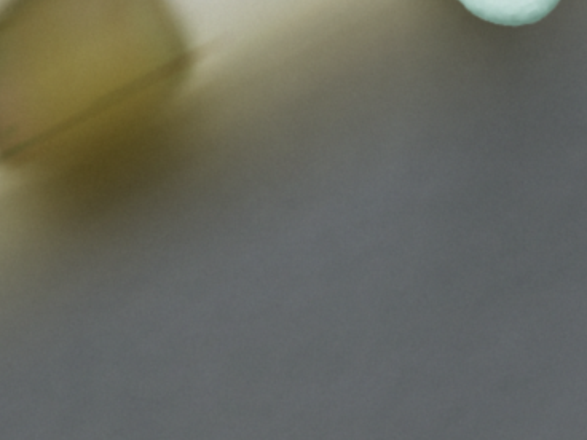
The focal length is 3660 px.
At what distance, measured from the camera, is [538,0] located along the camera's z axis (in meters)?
0.53

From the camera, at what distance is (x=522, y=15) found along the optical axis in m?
0.53

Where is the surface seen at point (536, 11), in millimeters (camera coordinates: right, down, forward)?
(35, -30, 526)

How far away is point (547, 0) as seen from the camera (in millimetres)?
526

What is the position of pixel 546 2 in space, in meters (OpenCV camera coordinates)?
(0.036, -0.031, 0.526)

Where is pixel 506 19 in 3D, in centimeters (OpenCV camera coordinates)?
(3.1, -2.9, 52.7)

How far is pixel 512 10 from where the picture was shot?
52.6 cm

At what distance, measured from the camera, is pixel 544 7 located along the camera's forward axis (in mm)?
526

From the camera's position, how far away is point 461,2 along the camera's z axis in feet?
1.74

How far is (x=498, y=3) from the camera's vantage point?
0.53 metres

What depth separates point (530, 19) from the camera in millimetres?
527

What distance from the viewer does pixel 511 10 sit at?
52.6cm
